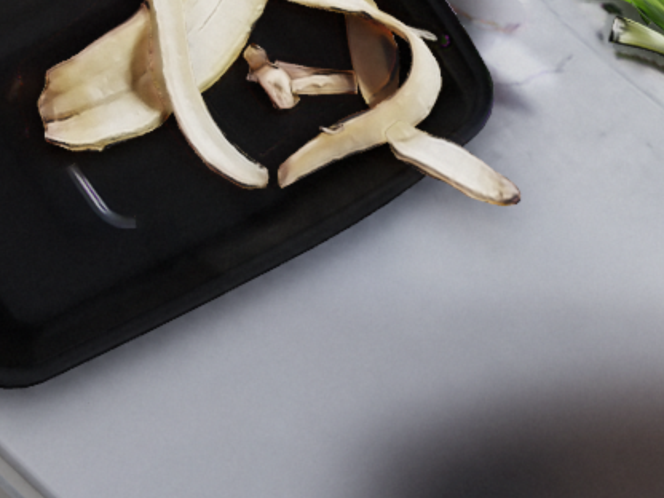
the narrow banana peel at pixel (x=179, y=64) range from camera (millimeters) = 525
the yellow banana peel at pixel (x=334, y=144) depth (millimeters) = 520
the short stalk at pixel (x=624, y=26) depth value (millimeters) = 560
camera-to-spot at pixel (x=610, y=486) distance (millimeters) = 493
